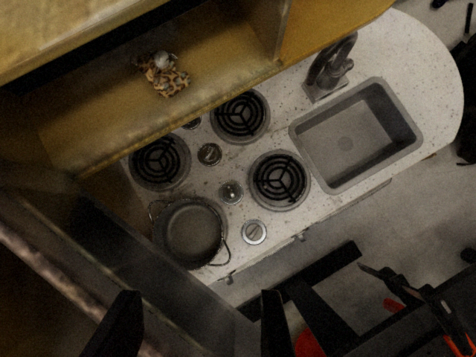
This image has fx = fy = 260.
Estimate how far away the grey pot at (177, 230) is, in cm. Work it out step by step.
Actual span ≈ 13.6 cm
Opposite edges: (151, 238), (223, 229)
Apparent span = √((223 - 151)² + (238 - 229)²) = 73 px
Depth = focal length × actual span / apparent span = 260 × 13.6 / 73 = 48.4 cm
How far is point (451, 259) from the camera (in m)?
1.085
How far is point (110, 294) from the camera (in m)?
0.160
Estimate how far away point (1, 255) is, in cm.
19.8
